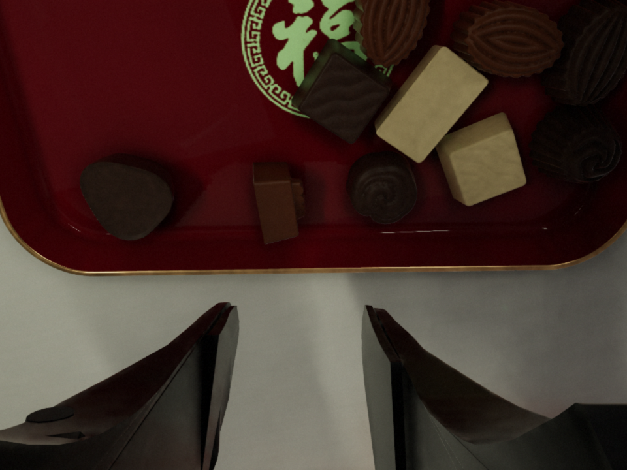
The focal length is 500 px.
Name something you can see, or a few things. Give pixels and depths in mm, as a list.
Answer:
- dark chocolate (336, 71): 170 mm
- white chocolate (440, 99): 175 mm
- brown chocolate (283, 205): 185 mm

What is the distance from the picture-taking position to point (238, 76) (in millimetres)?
183

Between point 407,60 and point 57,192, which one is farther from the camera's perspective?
point 57,192

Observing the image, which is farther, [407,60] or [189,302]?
[189,302]

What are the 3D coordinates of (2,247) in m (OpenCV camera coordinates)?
(-0.137, 0.006, 0.221)

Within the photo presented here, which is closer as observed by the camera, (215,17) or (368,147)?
(215,17)

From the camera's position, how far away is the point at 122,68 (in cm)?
18.2

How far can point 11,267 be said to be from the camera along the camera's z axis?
8.91 inches

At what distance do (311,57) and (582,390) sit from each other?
8.72 inches

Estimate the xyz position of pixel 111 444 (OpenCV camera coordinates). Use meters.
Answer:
(-0.026, 0.027, 0.065)

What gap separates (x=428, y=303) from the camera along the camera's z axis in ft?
0.78

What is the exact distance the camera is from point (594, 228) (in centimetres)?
20.2

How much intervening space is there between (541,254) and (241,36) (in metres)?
0.14

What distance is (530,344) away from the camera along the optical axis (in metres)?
0.25

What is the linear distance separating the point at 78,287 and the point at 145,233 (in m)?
0.06

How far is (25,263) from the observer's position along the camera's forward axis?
0.740 feet

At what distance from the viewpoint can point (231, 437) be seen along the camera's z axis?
28.1 cm

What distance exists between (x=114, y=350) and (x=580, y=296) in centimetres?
22.7
